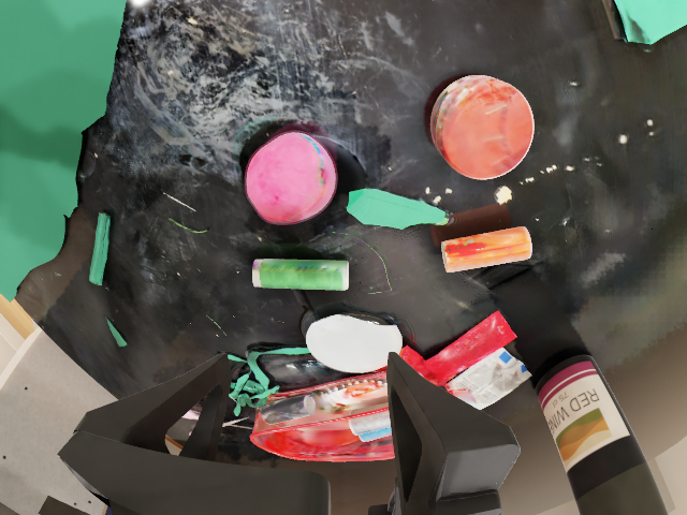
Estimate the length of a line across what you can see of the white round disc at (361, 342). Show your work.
Real size ≈ 6.8 cm
Edges: (306, 342), (402, 342)
Size in the image = 402 - 306 = 96 px
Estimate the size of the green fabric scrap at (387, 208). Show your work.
Real size ≈ 5.7 cm
Edges: (348, 203), (448, 217)
Size in the image = sqrt((448 - 348)^2 + (217 - 203)^2) = 101 px
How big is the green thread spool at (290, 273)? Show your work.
Real size ≈ 5.5 cm
Edges: (252, 272), (348, 275)
Size in the image = sqrt((348 - 252)^2 + (275 - 272)^2) = 96 px
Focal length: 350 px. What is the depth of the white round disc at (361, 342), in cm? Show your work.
Depth = focal length * real size / size in the image = 350 * 6.8 / 96 = 24.8 cm
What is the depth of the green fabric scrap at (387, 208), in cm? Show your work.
Depth = focal length * real size / size in the image = 350 * 5.7 / 101 = 19.8 cm
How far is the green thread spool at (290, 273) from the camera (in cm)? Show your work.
Depth = focal length * real size / size in the image = 350 * 5.5 / 96 = 20.1 cm
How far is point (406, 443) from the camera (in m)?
0.115
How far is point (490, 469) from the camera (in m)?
0.068
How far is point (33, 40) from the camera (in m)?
0.116
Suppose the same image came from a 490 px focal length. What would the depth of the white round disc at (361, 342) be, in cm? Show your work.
Depth = focal length * real size / size in the image = 490 * 6.8 / 96 = 34.7 cm
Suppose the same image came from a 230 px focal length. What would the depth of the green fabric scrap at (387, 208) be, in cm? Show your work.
Depth = focal length * real size / size in the image = 230 * 5.7 / 101 = 13.0 cm
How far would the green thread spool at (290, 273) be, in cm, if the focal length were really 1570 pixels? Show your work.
Depth = focal length * real size / size in the image = 1570 * 5.5 / 96 = 89.9 cm
